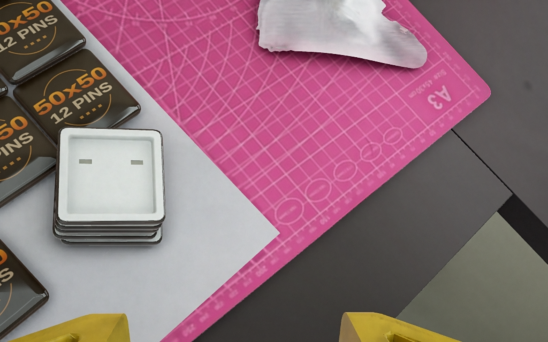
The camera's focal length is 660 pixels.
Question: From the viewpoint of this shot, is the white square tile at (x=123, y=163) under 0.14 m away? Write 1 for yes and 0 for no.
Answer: 0

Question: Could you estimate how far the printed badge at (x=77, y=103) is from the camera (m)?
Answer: Roughly 0.355 m.

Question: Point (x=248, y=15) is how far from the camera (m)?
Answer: Roughly 0.420 m.

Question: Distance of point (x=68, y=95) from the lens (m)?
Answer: Roughly 0.355 m.

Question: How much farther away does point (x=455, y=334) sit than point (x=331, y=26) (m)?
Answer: Roughly 0.782 m.

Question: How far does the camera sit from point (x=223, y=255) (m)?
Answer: Roughly 0.349 m.

